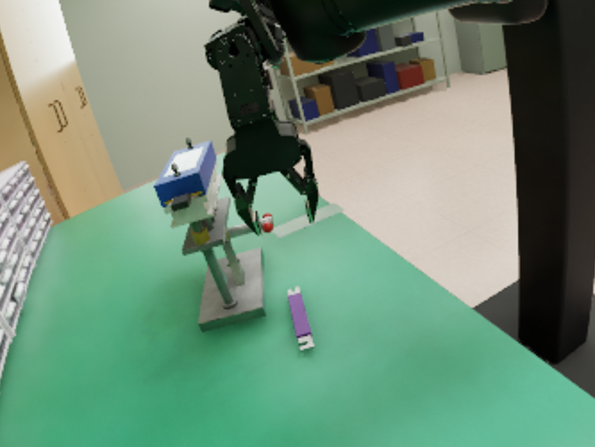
Question: Which is farther away in this picture, the surface at (520, 329) or the surface at (208, 183)?
Answer: the surface at (520, 329)

Question: Which is closest to the camera between the surface at (304, 317) and the surface at (465, 356)?
Answer: the surface at (465, 356)

Question: Estimate, in the real 3D scene, the distance from the white tray at (206, 206) to the blue tray at (199, 160). No need to be exact. Spell it out.
Answer: seven centimetres

Question: If you stretched a string from the surface at (304, 317) straight to the surface at (79, 385), how long would it be? No need to be exact. Spell it out.
Answer: thirty-six centimetres

Question: Who's farther from the camera here, the surface at (281, 2) or the surface at (526, 8)?
Answer: the surface at (526, 8)

Question: The surface at (208, 183) and the surface at (281, 2): distance? No need to be exact. Spell it out.
Answer: twenty-seven centimetres

Question: What's the range from the camera to the blue tray at (199, 160)? No need to be exact. Spell it out.
Answer: sixty-one centimetres

Question: Would you say the white tray at (206, 206) sits under 30 centimetres away from the camera?
Answer: no

